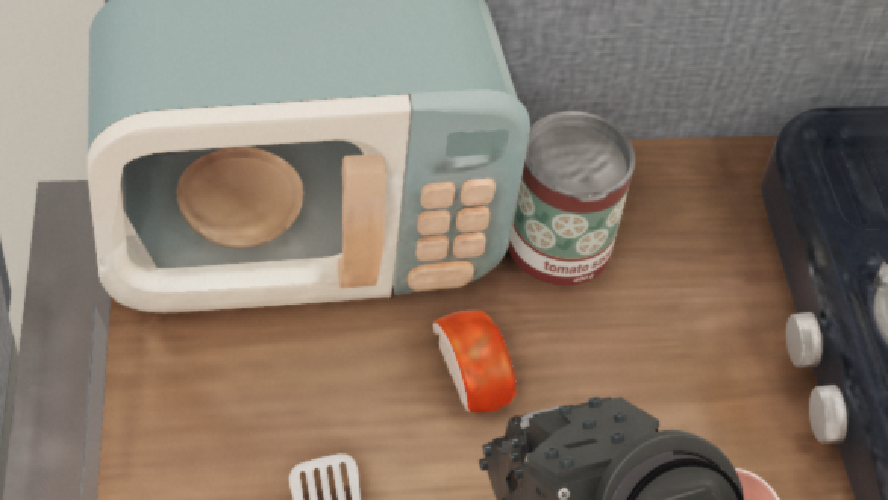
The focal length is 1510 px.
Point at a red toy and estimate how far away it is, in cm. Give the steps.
Location: (472, 352)
Opposite edges: (458, 312), (497, 408)
Size in pixels = sqrt((497 - 458)^2 + (408 - 312)^2) = 104 px
Actual size ≈ 5.6 cm
Distance = focal length * actual size / size in pixels = 1510 * 5.6 / 104 = 81.3 cm
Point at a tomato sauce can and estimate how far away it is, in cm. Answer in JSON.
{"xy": [546, 232], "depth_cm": 82.1}
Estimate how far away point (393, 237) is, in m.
0.794
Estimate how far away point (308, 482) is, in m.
0.737
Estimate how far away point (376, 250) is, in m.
0.772
